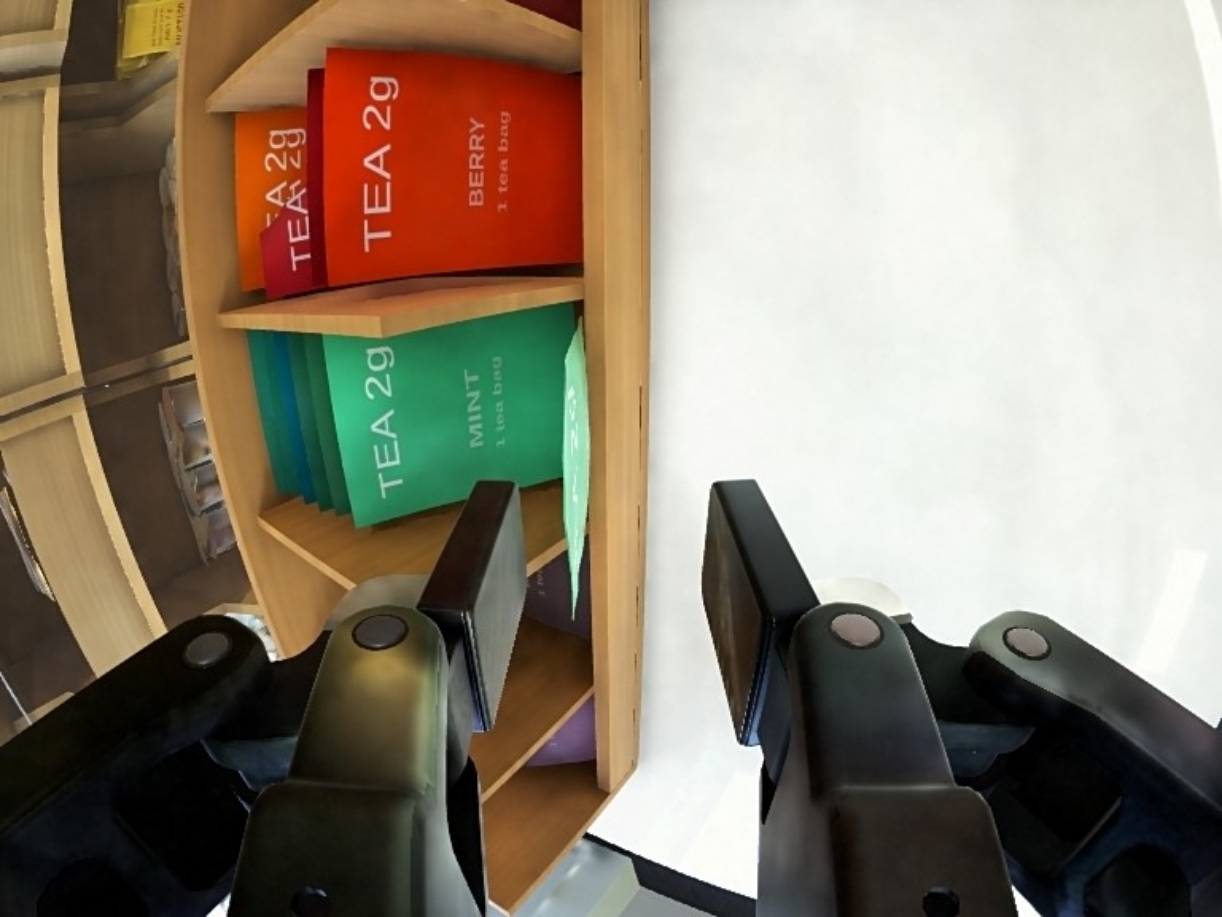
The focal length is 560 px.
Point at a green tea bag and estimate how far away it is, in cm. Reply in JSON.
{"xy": [575, 395], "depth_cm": 11.8}
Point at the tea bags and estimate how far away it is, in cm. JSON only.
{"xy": [385, 206], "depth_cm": 11.7}
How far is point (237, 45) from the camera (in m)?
0.114
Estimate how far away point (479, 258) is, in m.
0.138
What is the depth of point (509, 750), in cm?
16.4
